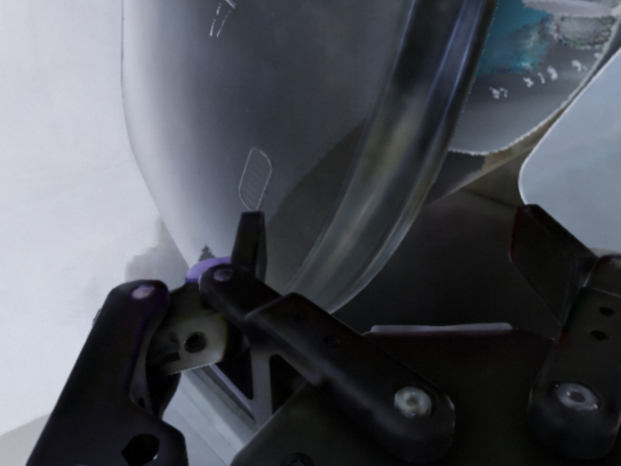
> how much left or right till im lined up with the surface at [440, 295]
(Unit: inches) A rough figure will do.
5 inches to the right
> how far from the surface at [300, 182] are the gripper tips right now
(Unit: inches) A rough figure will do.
2 inches
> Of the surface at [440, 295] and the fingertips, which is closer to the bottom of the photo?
the surface at [440, 295]
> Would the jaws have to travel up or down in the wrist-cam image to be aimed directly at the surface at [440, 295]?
down
